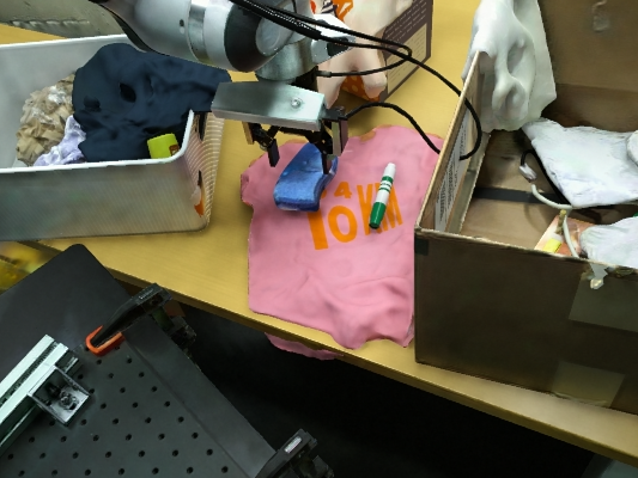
camera range to the white cloth at column 511, row 32 ... 31.6 in.
camera depth of the green marker at column 390, row 175 ... 38.3 in.
deeper of point column 263, row 11 and point column 8, row 345 ... Point column 8, row 345.
point column 113, row 445 camera range ... 27.2 in.
point-to-point distance the white cloth at column 511, row 32–point column 8, row 345 ... 28.4 in.
z offset point column 219, row 253 from point column 447, row 313 ... 10.2 in.
depth reading for point column 34, row 23 ... 54.4 in.
camera depth of point column 382, row 261 ... 35.1 in.
